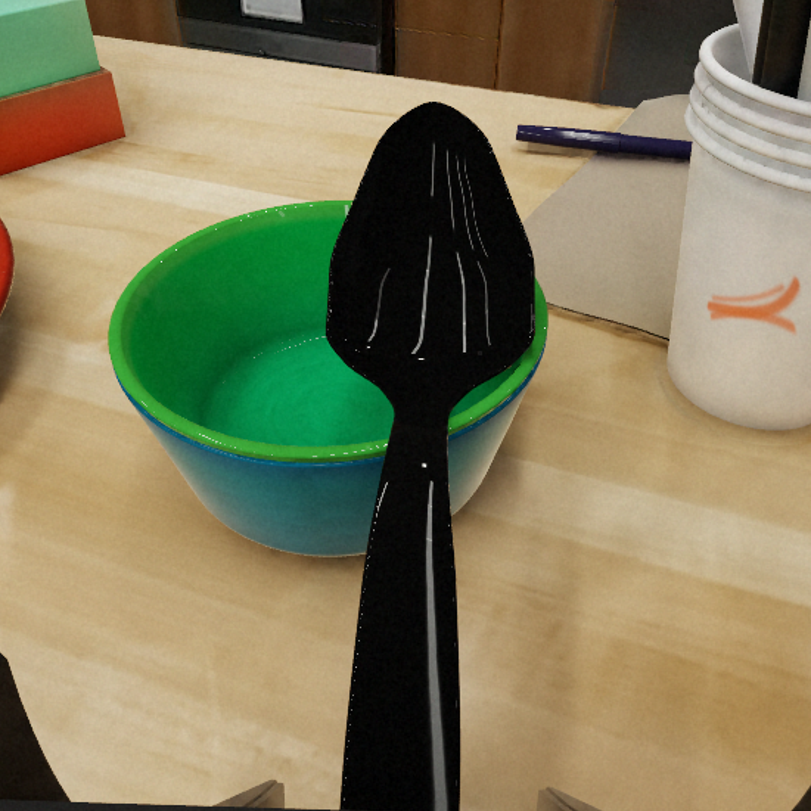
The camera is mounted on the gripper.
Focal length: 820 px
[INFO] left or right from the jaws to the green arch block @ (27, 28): left
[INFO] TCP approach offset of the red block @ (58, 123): 32.0 cm
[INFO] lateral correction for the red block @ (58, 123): 18.3 cm to the left
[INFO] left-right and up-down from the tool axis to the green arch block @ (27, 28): 18.5 cm to the left, then 13.3 cm up
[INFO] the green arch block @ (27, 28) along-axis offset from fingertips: 30.6 cm
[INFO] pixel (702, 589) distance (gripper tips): 10.8 cm
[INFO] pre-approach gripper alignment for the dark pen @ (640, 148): 11.4 cm to the right, then 7.6 cm up
